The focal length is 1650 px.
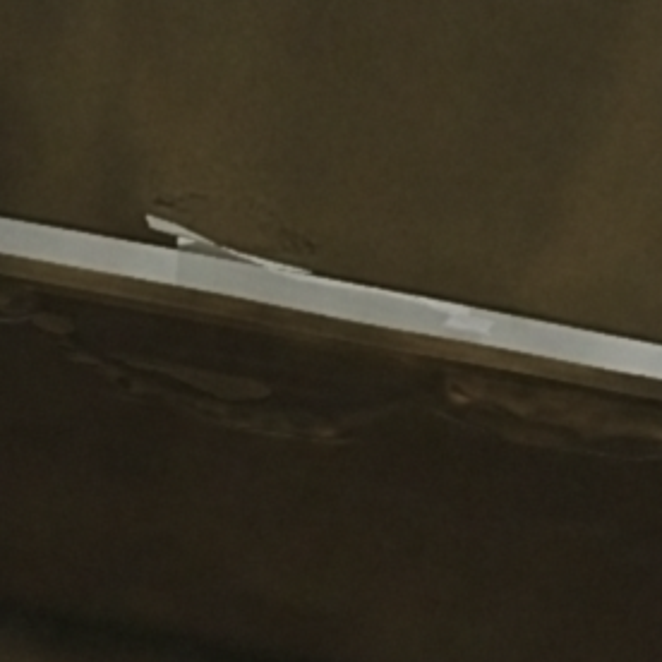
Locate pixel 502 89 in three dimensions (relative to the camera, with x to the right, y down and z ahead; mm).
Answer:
(19, -27, 188)

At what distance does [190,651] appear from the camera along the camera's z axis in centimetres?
33.3

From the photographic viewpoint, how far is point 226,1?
0.604 feet

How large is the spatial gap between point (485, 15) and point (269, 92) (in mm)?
25

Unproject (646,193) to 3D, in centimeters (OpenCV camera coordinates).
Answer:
(3.6, -1.6, 19.2)

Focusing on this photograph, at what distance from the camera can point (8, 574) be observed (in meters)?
0.308

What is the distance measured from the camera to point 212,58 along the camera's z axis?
18.6 cm

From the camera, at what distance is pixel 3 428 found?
9.38 inches

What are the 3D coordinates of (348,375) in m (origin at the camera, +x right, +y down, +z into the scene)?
(0.002, 0.005, 0.203)

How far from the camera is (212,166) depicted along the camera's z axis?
0.190 meters

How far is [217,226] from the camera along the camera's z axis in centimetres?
19.2

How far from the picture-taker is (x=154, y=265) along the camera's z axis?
0.372 metres

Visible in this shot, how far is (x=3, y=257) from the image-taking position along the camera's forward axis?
7.54 inches
